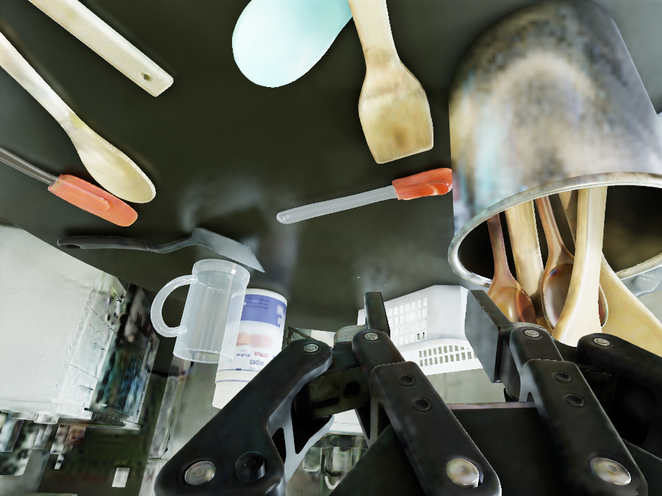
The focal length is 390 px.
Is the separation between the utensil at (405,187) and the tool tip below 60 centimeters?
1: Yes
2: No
1
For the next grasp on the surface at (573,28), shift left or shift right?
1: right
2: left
1
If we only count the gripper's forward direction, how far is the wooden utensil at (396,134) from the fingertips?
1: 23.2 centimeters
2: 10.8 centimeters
1
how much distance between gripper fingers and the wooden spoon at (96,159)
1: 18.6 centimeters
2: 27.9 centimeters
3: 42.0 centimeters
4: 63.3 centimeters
3
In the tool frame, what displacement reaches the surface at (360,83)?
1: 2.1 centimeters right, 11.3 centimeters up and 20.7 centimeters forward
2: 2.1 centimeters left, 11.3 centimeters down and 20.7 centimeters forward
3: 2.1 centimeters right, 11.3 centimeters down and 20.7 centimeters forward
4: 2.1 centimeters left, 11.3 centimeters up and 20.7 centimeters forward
4
